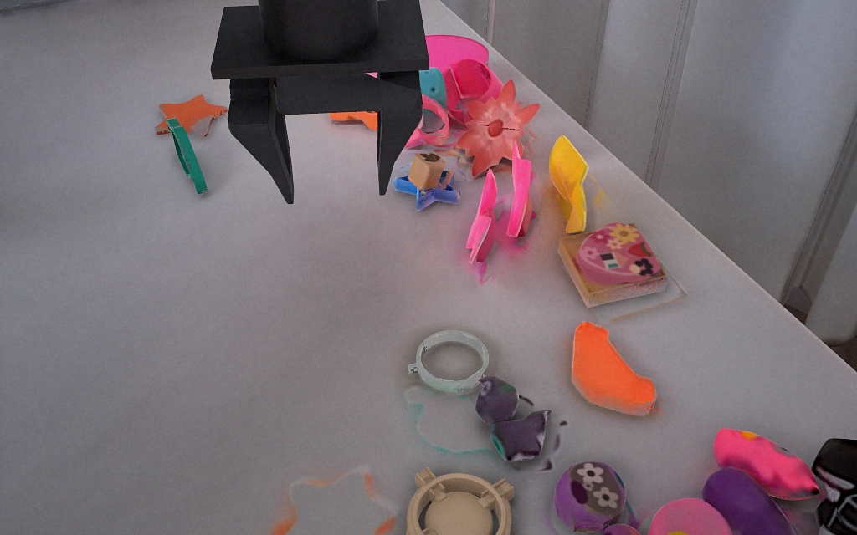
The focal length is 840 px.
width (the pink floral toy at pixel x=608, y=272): 5 centimetres
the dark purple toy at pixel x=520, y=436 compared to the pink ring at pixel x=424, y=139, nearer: the dark purple toy
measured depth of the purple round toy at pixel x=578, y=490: 41 centimetres
